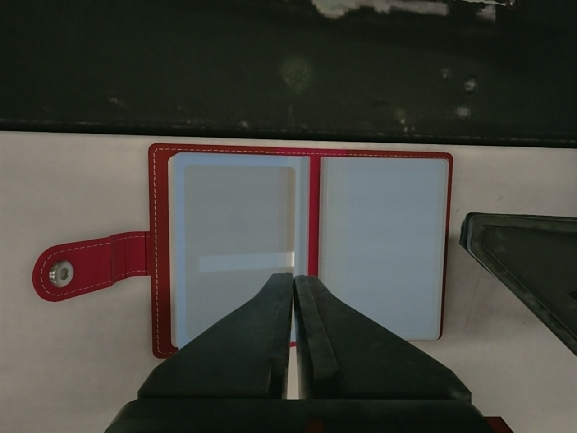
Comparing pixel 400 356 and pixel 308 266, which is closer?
pixel 400 356

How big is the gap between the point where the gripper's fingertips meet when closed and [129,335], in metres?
0.092

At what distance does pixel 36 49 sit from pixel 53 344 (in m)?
0.133

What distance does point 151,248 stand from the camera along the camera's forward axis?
0.177 metres

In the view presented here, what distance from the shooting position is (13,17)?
15.6cm

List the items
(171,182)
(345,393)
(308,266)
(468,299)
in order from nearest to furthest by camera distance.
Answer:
(345,393) < (171,182) < (308,266) < (468,299)

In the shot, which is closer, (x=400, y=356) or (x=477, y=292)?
(x=400, y=356)

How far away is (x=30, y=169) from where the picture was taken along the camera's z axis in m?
0.166

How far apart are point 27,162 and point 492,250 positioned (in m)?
0.192

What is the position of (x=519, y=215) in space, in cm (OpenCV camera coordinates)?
(7.7, 0.0, 12.4)

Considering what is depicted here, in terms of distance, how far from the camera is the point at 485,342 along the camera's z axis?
228 millimetres

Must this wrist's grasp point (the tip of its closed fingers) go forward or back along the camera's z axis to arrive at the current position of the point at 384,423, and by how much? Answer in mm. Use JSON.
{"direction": "back", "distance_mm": 84}

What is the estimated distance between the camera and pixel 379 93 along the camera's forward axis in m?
0.195

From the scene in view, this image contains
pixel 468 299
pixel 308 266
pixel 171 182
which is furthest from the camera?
pixel 468 299

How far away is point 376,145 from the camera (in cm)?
20.0

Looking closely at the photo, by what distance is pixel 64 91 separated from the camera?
163 millimetres

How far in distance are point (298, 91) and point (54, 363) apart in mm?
176

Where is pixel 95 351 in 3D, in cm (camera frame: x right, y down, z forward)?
(-9.3, 6.5, 17.9)

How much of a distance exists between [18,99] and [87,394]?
14.0cm

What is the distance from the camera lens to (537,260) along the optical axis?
121 millimetres

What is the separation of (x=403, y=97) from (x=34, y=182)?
185mm

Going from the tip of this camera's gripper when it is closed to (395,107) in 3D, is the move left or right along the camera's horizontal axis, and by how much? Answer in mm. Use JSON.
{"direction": "right", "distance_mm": 55}

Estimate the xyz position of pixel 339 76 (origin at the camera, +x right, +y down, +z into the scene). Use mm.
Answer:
(26, -71, 189)

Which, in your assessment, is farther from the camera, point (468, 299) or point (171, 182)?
point (468, 299)

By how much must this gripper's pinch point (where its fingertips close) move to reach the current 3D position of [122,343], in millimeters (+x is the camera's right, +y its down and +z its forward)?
(-83, 26, 40)

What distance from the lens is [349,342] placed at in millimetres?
82

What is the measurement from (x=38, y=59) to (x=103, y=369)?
0.474 feet
